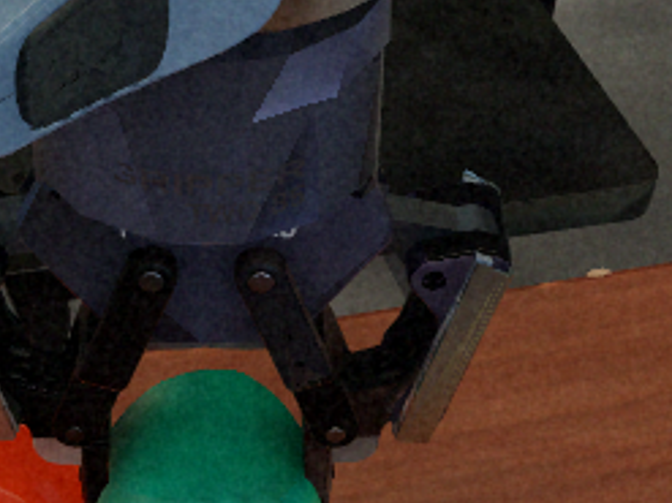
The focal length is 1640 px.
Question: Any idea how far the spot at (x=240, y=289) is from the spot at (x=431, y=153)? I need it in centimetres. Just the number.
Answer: 42.4

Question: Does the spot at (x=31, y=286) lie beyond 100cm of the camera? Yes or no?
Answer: no

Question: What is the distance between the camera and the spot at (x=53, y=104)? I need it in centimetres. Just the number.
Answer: 26.2

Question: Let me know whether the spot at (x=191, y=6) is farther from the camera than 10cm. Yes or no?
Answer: yes

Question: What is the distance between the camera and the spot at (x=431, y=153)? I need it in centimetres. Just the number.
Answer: 78.0

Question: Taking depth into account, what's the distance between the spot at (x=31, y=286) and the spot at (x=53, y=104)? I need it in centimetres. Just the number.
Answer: 44.9

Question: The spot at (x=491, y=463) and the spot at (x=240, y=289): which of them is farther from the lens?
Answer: spot at (x=491, y=463)

